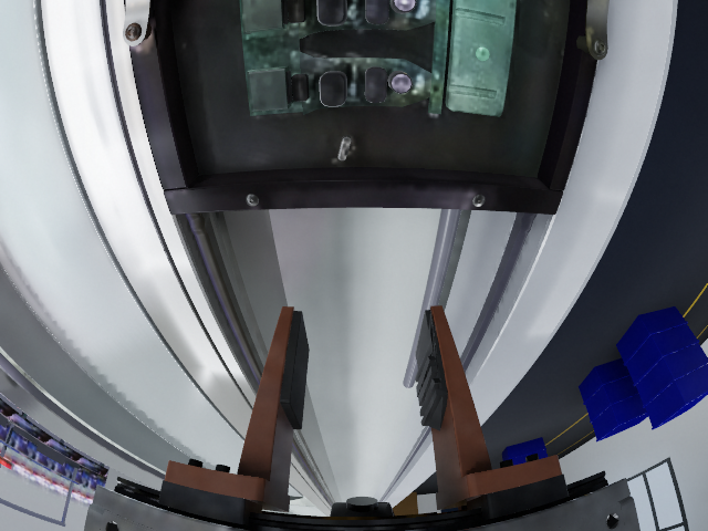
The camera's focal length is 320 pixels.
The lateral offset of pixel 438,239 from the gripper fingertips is 6.4 centimeters right.
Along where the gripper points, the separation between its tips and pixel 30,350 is 0.7 centimeters.
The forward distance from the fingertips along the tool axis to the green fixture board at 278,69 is 3.5 centimeters.
